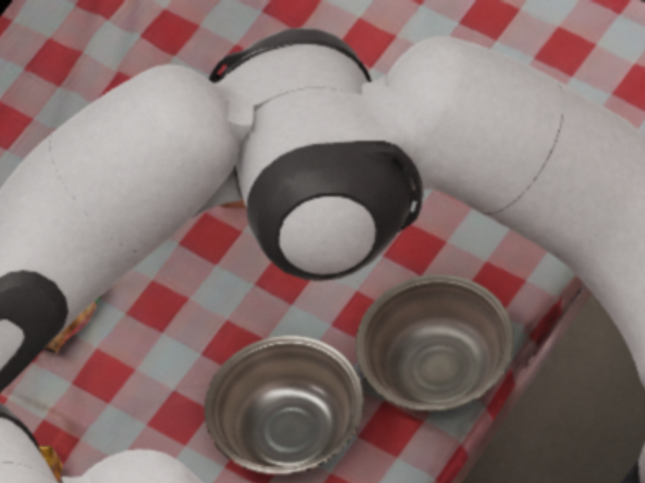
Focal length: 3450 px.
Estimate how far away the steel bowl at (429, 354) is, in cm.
290.8
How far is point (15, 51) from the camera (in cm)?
314.0
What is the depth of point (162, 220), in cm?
241.1
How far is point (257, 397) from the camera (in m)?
2.93
